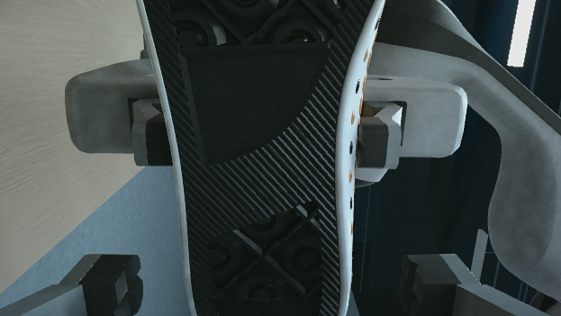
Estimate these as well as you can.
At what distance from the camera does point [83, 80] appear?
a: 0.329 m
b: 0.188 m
b: 0.188 m
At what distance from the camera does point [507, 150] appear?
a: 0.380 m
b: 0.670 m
a: 0.380 m
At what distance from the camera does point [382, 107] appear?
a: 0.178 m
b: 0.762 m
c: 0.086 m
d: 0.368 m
a: 0.178 m
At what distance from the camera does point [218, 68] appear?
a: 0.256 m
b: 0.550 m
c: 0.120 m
c: 0.120 m
